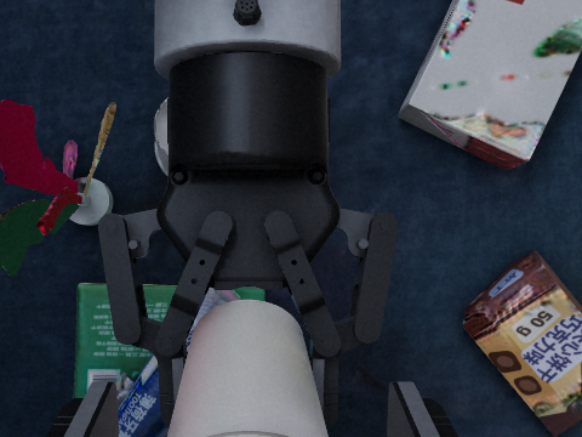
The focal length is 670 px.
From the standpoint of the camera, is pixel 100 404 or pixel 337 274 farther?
pixel 337 274

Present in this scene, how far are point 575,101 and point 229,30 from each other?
42.1cm

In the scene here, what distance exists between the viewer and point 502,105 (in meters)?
0.542

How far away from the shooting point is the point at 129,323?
0.967 feet

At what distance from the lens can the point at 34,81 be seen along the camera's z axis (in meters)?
0.569

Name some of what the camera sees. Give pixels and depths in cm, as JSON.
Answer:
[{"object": "colourful decoration", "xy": [11, 147], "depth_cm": 44.0}]

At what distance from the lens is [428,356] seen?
57.3 cm

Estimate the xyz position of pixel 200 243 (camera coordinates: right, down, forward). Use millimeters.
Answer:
(-40, 11, 292)

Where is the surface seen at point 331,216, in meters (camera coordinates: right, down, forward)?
(0.018, -0.001, 0.304)

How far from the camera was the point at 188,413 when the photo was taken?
24.1cm

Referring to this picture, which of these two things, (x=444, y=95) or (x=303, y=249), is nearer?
(x=303, y=249)

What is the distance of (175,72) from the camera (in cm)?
29.5

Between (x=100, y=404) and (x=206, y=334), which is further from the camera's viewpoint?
(x=206, y=334)

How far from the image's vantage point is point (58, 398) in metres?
0.554

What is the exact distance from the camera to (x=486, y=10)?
21.50 inches

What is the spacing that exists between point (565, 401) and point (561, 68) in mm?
265

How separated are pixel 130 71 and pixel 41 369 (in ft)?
0.874

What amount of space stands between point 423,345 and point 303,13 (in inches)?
14.42
